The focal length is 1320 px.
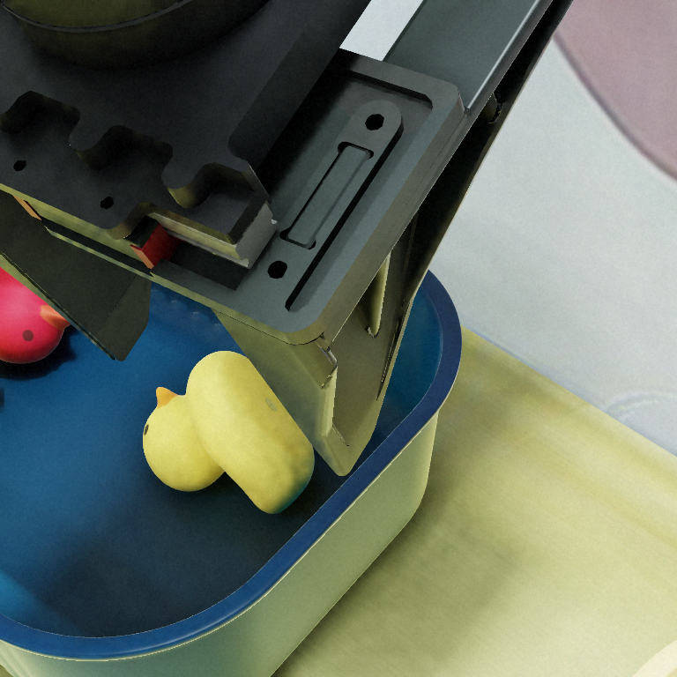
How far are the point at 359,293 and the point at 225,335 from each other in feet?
0.792

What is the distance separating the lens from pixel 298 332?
0.201 metres

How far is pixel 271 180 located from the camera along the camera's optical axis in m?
0.218

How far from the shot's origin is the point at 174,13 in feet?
0.667

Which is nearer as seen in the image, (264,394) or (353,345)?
(353,345)

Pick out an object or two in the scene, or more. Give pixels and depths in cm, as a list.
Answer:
- yellow rubber duck (186,442): 38.4 cm

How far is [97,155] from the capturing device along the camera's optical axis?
21.0 cm

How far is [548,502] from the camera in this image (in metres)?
0.394

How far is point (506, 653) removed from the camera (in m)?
0.359

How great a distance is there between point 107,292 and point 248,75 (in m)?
0.106

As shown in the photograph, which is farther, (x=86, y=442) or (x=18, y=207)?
(x=86, y=442)

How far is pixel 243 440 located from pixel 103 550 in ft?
0.193

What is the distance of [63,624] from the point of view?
1.224ft

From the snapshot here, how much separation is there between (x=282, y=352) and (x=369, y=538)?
16.0cm

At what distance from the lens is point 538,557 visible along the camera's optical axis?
1.247ft

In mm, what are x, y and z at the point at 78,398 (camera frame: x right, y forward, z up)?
(-86, 435, -20)

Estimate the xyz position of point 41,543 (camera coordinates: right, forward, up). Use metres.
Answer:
(-0.089, 0.394, -0.061)

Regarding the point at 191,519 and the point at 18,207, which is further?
the point at 191,519
